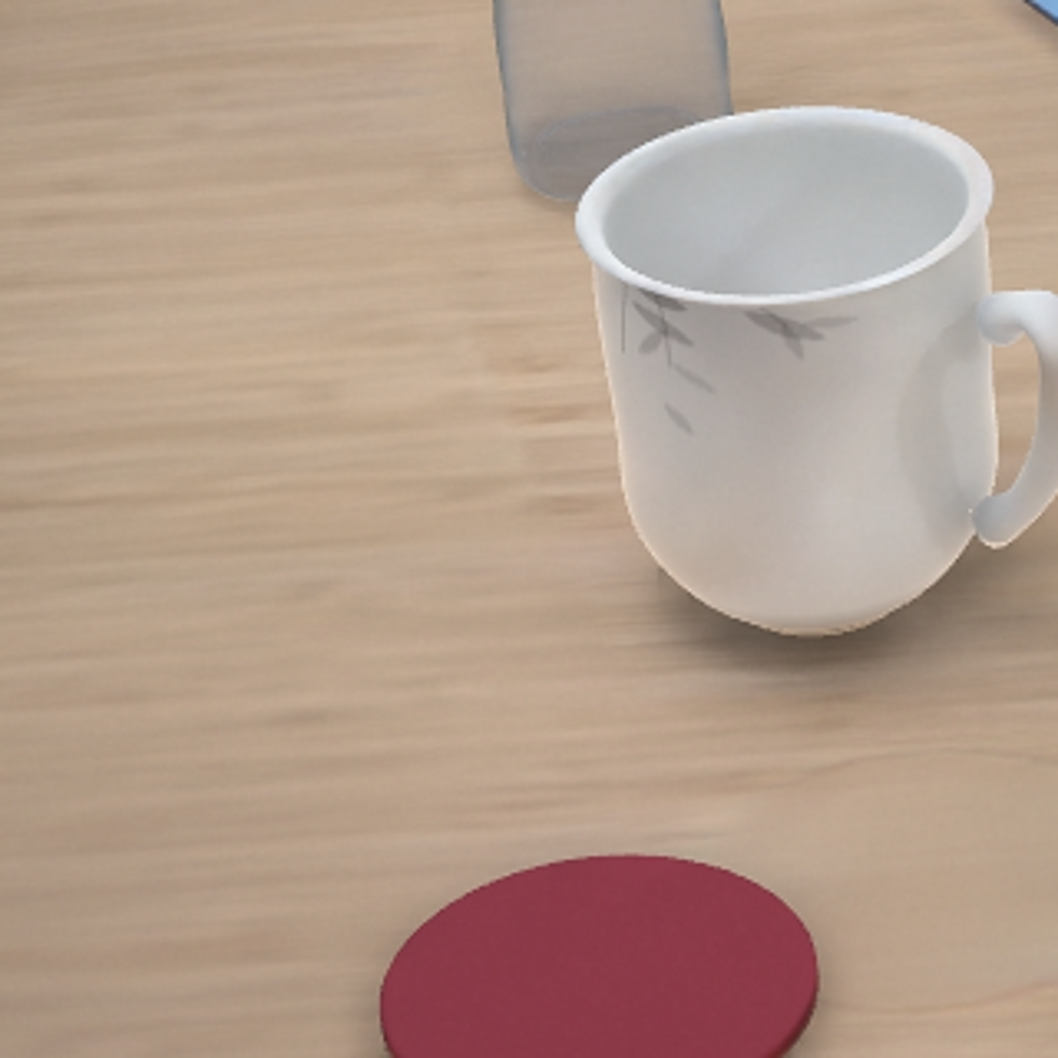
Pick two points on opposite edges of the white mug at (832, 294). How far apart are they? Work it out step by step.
True size ≈ 11.9 cm
Edges: (798, 109), (890, 611)
Apparent size = sqrt((890 - 798)^2 + (611 - 109)^2) = 510 px
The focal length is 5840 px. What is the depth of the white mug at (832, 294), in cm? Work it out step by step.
Distance = focal length * true size / apparent size = 5840 * 11.9 / 510 = 136.3 cm
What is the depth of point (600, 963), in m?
1.241
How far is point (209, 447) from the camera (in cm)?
144.6
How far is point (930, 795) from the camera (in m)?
1.293
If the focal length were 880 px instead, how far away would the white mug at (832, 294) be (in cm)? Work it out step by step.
Distance = focal length * true size / apparent size = 880 * 11.9 / 510 = 20.5 cm
